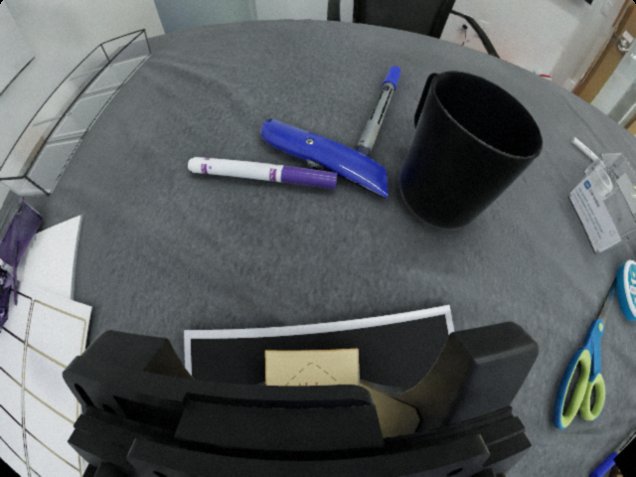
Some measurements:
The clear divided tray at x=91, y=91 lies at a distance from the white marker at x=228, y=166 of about 29.1 cm.
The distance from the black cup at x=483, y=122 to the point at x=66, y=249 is 41.1 cm.
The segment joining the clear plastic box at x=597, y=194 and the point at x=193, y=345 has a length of 41.3 cm.
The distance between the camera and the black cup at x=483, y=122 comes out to 17.6 cm.
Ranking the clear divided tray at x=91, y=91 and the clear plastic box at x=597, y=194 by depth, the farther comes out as the clear divided tray.
